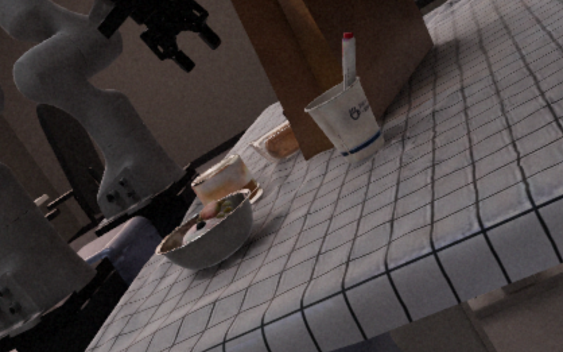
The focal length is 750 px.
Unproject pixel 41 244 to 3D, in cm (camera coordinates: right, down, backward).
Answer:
(-35.8, 10.2, -109.3)

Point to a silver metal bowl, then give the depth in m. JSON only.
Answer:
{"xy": [224, 236], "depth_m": 0.828}

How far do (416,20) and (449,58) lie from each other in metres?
0.168

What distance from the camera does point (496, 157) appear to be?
65.9 centimetres

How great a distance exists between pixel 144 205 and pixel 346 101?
749 mm

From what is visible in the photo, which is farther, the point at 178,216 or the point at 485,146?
the point at 178,216

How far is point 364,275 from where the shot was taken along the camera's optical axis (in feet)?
1.914

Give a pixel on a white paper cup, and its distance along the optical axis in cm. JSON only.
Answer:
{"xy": [346, 120], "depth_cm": 89.4}

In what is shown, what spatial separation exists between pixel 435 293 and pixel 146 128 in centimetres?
110.8

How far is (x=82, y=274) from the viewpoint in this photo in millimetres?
1119

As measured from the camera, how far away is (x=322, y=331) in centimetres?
58.9

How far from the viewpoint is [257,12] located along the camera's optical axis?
1.036 metres

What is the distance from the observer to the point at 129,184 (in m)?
1.551

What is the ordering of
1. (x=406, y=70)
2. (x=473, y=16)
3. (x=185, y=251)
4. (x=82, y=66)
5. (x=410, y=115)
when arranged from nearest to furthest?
(x=185, y=251)
(x=410, y=115)
(x=406, y=70)
(x=473, y=16)
(x=82, y=66)

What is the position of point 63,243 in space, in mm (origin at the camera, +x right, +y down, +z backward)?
(-335, 104, -1133)

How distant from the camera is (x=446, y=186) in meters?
0.662

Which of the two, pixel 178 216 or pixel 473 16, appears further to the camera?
pixel 178 216

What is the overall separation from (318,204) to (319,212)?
0.031m

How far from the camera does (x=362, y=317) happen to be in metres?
0.579
